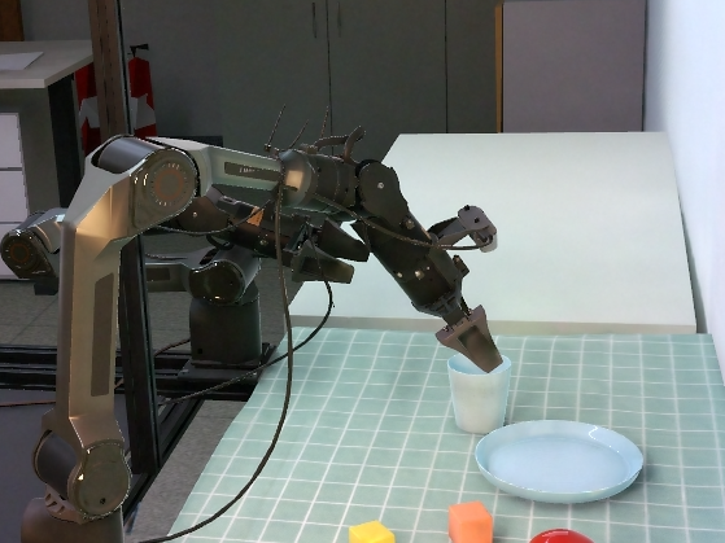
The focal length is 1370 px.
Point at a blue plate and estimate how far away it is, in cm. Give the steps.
Position in the image: (564, 452)
Endpoints: (475, 461), (643, 461)
Apparent size = 643 - 475 = 168 px
Real size ≈ 18.1 cm
Depth = focal length * real size / apparent size = 1370 * 18.1 / 168 = 147.6 cm
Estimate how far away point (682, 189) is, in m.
2.504
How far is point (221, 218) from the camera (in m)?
1.793
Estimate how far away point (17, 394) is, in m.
1.906
